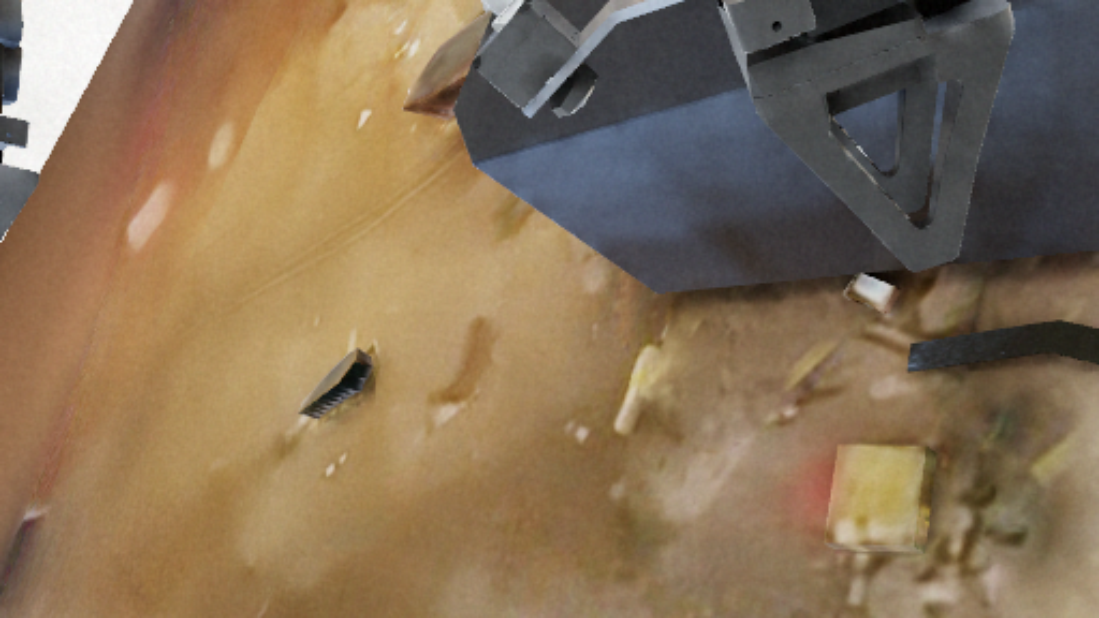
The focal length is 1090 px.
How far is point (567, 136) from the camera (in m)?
0.714
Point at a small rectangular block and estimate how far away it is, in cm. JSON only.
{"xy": [861, 284], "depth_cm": 78.1}
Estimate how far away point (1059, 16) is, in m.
0.473
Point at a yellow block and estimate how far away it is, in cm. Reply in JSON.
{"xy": [902, 483], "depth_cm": 67.5}
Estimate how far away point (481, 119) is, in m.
0.816
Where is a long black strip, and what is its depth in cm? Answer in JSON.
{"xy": [990, 348], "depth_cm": 68.2}
